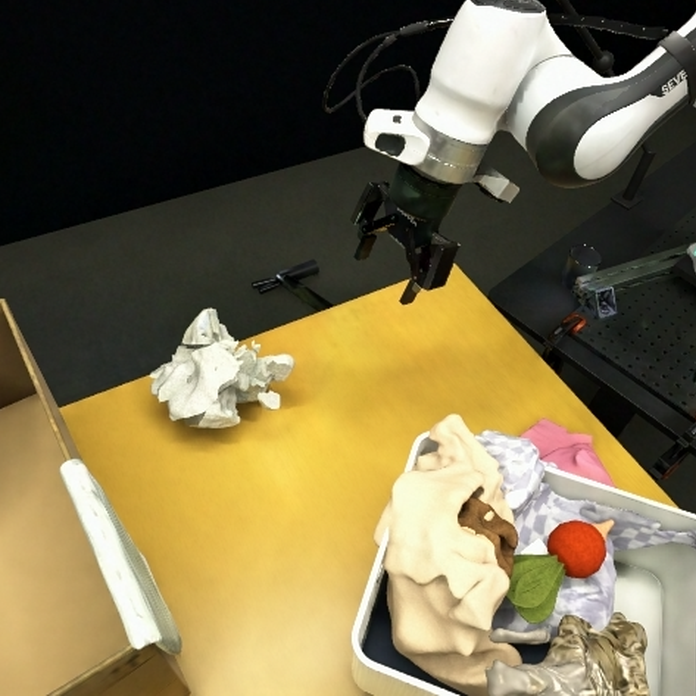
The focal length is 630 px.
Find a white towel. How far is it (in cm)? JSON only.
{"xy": [208, 390], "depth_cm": 88.2}
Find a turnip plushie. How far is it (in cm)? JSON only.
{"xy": [561, 555], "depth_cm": 72.8}
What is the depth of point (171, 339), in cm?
201.2
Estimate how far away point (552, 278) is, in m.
1.225
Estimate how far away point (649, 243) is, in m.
1.310
